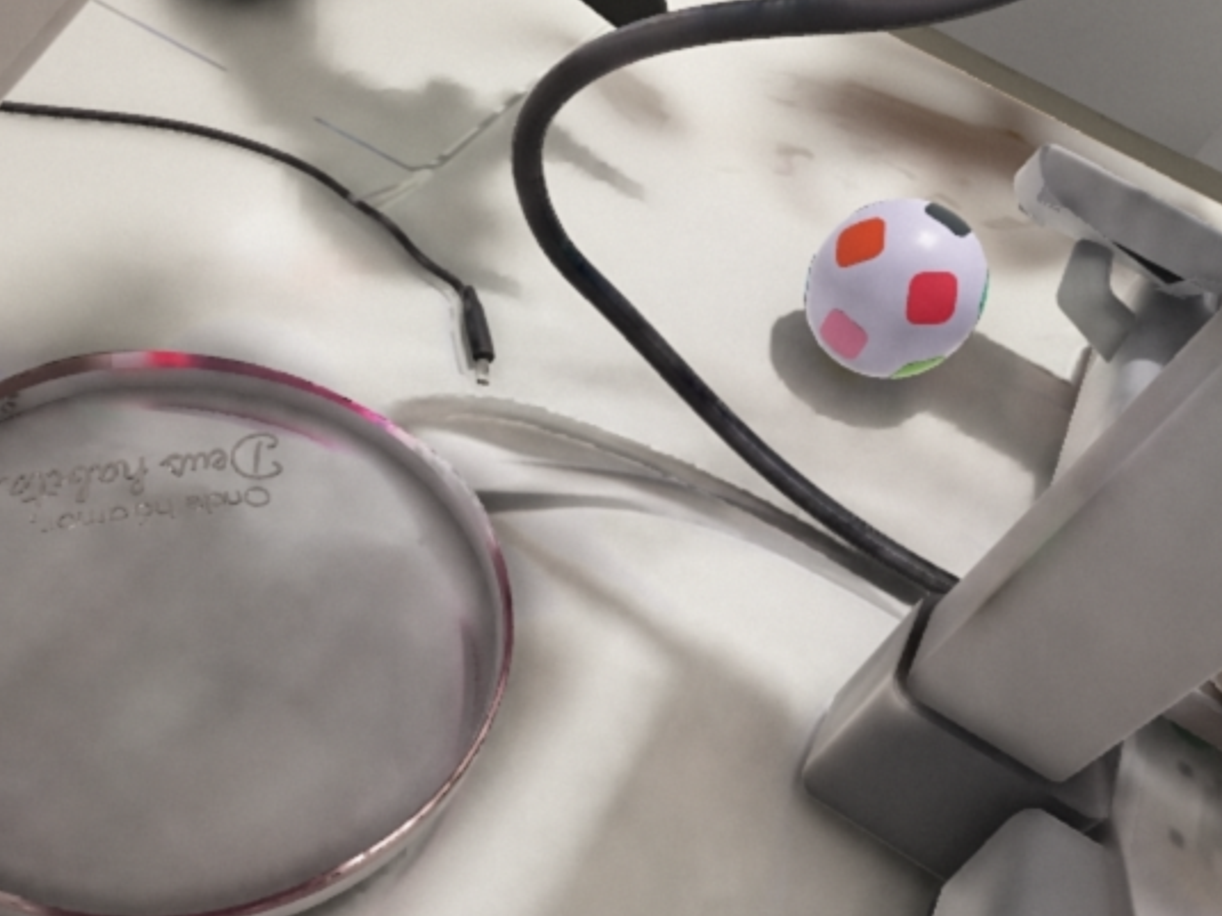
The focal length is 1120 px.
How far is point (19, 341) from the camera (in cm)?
35.3
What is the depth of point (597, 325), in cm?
42.8
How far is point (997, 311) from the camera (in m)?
0.505
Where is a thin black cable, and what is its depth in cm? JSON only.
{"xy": [480, 343], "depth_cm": 39.4}
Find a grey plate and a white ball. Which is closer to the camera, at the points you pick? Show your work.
Grey plate: at (186, 672), depth ≈ 29.6 cm
White ball: at (866, 291), depth ≈ 40.5 cm
Compare the depths: 29.6 < 40.5
Closer to the camera: grey plate
